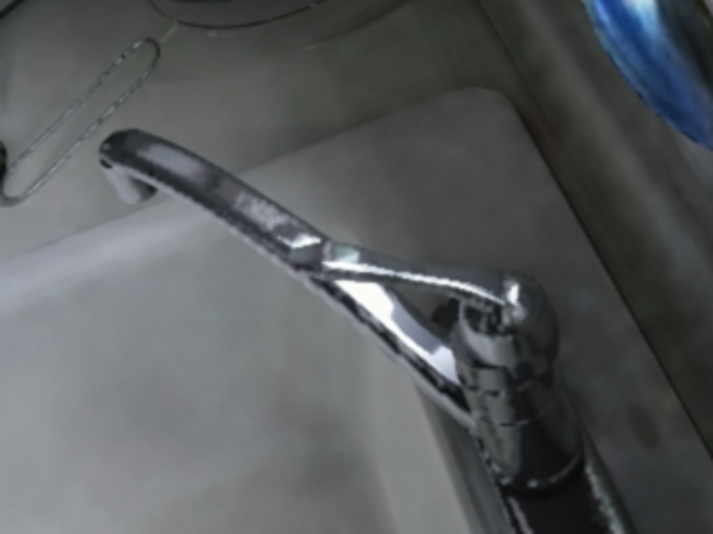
- Depth reading at the faucet at pixel 493,325?
- 66.0 cm.
- Looking at this photo, what's the depth of pixel 333,402?
- 99.7 cm.
- Next, the distance between pixel 59,198 and the faucet at pixel 493,325.
- 46.6 cm.
- Less than 45 cm between the lens and pixel 477,179?
- No.
- Depth estimate for pixel 391,331, please.
- 73.3 cm.
- what depth is pixel 42,63 at
- 116.0 cm.
- How far is pixel 42,312 from pixel 391,331?
- 31.6 cm.
- Give me the direct distance from pixel 477,179 to pixel 333,402.
- 19.0 cm.
